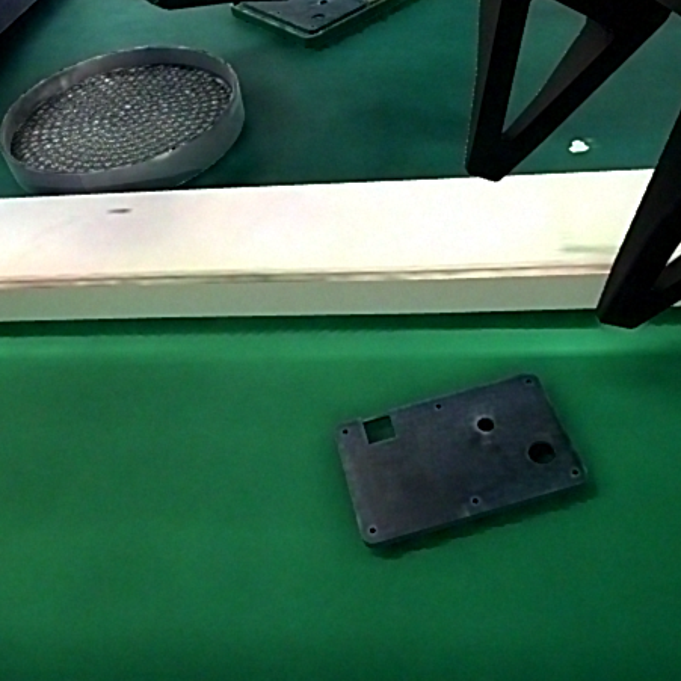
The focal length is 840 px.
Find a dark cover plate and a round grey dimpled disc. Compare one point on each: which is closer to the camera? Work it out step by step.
Dark cover plate: at (409, 488), depth ≈ 25.4 cm
Round grey dimpled disc: at (187, 100), depth ≈ 42.9 cm
Depths: 25.4 < 42.9
Closer: dark cover plate
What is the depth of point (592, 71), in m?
0.267
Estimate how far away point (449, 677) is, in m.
0.216
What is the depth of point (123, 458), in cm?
27.9
